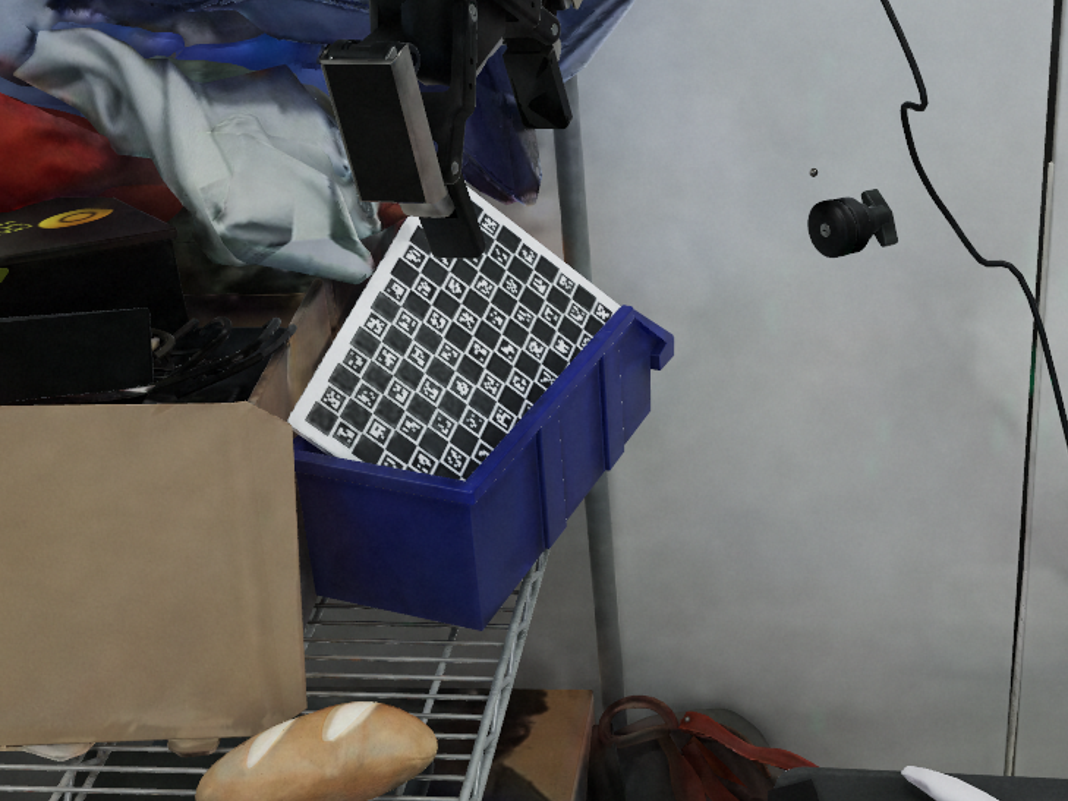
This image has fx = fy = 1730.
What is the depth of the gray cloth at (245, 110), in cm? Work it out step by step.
Physical size ≈ 12.7 cm
Edge pixels: (170, 190), (287, 66)
Size in the image = √((287 − 170)² + (190 − 66)²) = 170 px
Depth = focal length × physical size / size in the image = 1730 × 12.7 / 170 = 129.2 cm
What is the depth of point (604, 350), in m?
1.316
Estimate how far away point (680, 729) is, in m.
1.840
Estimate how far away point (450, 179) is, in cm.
64.3
